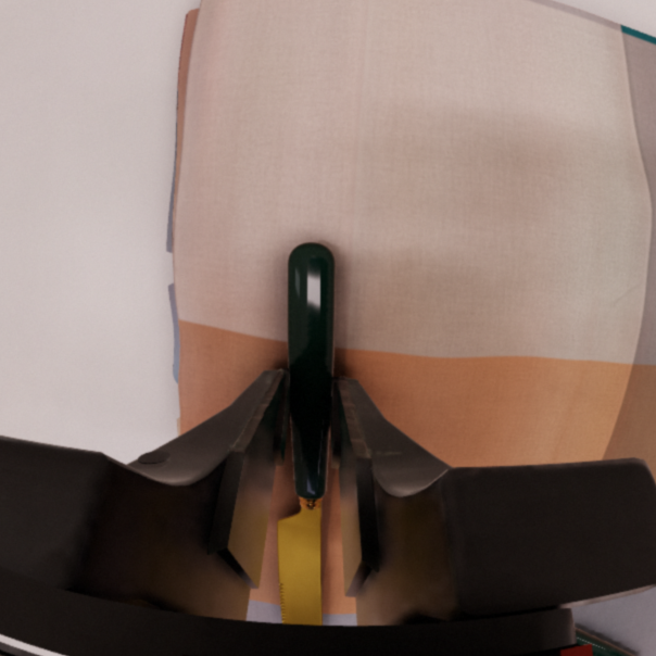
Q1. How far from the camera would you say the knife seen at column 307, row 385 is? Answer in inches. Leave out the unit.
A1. 5.7

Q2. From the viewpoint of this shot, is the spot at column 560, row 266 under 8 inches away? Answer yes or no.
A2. Yes.

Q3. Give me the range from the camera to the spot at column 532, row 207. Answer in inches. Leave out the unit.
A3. 5.6

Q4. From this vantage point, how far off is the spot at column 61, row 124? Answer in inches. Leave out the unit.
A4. 5.5

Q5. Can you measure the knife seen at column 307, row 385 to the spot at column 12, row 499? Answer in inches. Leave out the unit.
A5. 4.5

